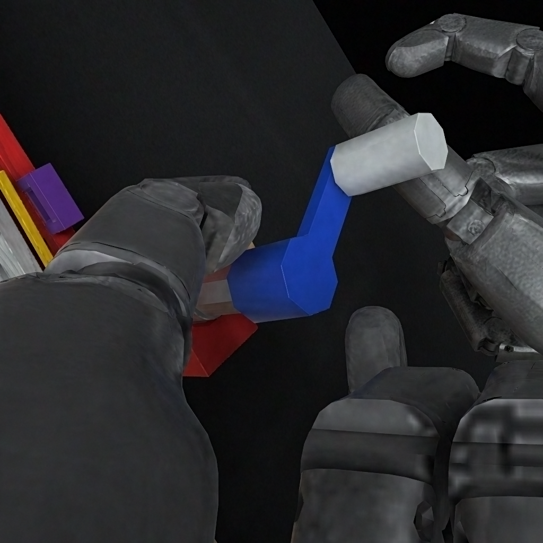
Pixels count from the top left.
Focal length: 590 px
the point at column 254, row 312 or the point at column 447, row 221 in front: the point at column 254, row 312
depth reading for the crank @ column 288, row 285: 0.136 m
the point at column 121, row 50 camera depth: 0.323 m
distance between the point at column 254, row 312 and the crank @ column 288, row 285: 0.016 m
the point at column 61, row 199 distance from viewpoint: 0.185 m
